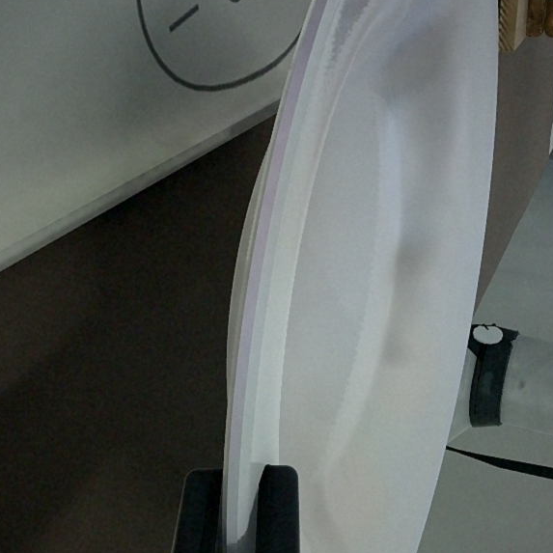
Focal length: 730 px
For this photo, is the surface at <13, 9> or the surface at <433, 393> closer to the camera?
The surface at <13, 9>.
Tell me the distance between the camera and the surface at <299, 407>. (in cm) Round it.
19cm.
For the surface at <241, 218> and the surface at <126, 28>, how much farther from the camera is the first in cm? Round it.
8cm.
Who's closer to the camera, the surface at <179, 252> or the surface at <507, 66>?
The surface at <179, 252>.
